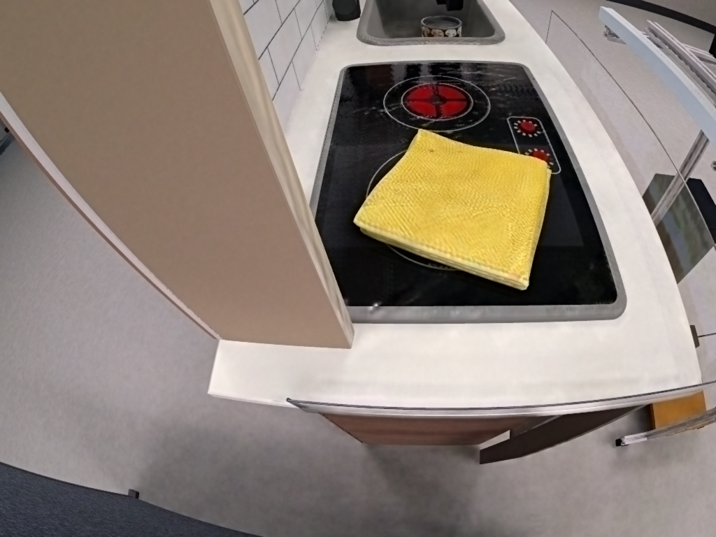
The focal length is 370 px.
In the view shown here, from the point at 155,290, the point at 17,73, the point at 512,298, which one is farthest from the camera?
the point at 155,290

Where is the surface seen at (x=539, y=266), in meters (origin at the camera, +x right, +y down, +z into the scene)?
(0.102, -0.001, 0.188)

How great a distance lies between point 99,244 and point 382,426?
138.2cm

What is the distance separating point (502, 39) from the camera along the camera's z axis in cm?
34.7

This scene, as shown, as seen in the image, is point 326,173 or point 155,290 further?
point 155,290

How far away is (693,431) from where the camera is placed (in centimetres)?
60.8

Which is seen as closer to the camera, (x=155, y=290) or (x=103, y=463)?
(x=103, y=463)

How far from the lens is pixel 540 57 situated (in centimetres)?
32.3

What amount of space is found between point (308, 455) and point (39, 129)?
0.841 m

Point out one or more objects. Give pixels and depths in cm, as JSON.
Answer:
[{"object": "yellow towel", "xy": [494, 242], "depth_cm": 18.7}]

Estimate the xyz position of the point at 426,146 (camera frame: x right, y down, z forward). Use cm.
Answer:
(4.7, -8.4, 23.9)

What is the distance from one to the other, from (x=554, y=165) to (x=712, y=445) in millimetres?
1041

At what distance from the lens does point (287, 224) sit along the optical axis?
0.327 feet

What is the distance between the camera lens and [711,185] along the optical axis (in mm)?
1003

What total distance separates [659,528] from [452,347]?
0.960 metres

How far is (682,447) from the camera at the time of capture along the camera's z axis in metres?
0.597

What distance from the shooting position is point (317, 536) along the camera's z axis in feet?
2.162

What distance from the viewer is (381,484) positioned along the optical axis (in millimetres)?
712
